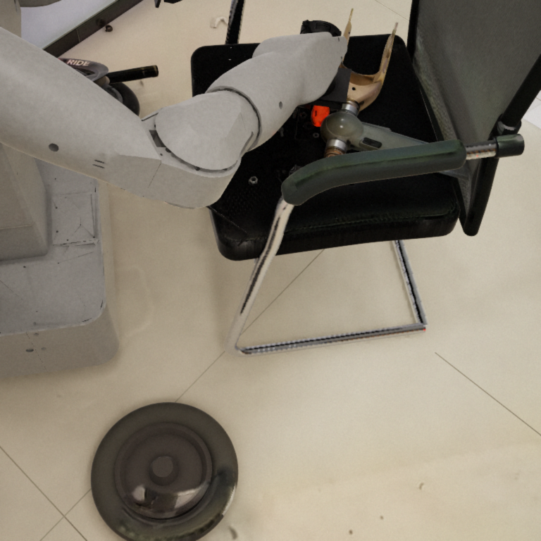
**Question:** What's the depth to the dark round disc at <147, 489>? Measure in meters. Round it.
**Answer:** approximately 1.5 meters

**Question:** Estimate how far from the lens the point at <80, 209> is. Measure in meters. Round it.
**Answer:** approximately 1.6 meters

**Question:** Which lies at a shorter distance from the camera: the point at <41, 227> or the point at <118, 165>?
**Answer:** the point at <118, 165>

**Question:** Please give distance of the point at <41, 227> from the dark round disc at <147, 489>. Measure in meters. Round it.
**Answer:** approximately 0.6 meters

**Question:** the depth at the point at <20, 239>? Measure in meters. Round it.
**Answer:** approximately 1.5 meters

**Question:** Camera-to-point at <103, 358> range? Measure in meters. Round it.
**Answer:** approximately 1.6 meters

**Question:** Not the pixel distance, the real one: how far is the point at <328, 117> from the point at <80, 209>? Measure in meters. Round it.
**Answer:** approximately 0.6 meters

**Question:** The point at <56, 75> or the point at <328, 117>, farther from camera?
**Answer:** the point at <328, 117>

